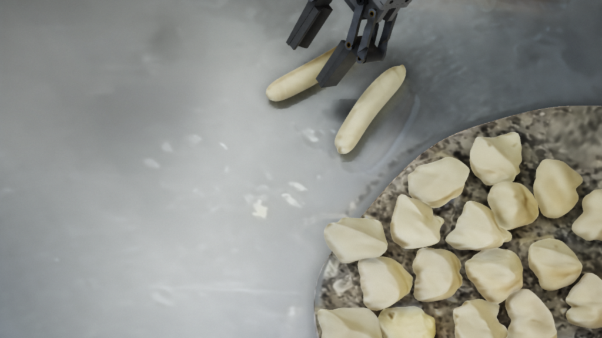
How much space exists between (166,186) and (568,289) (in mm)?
416

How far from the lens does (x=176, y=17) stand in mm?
2539

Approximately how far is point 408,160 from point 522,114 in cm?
12.5

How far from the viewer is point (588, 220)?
236.9cm

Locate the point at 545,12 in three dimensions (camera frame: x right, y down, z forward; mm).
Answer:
(256, -165, 2536)

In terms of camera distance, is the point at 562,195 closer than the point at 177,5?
Yes

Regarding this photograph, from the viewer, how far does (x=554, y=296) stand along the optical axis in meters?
2.35

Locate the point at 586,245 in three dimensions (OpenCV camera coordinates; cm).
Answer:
(28.0, 7.5, 238.0)

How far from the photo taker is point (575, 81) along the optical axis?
2494 millimetres

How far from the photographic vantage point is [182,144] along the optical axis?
8.084ft

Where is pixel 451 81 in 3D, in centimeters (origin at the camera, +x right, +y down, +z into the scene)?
(15.5, -9.1, 249.6)

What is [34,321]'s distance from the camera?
2.37 meters

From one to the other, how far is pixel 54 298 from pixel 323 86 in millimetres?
345

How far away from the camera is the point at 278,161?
2452mm

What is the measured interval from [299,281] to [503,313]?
0.668 ft

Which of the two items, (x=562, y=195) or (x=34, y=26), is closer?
(x=562, y=195)

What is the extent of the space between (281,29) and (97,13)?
7.65 inches

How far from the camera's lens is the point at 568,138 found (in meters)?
2.44

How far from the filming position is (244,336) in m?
2.36

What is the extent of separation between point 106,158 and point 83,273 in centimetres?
13.2
